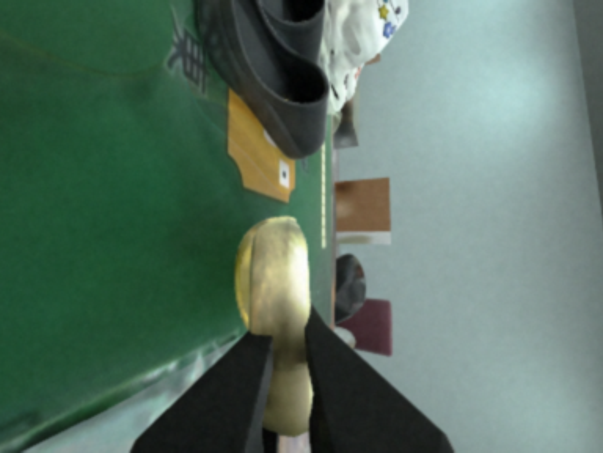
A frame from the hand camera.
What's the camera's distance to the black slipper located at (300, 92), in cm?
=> approximately 42.4 centimetres
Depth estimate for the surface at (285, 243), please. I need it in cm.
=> approximately 8.9 centimetres
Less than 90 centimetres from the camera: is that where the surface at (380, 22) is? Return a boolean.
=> true
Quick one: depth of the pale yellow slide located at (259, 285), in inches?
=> approximately 3.0 inches
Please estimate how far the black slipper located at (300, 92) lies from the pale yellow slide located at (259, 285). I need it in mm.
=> approximately 429 millimetres
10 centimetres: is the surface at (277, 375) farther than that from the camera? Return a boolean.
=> false
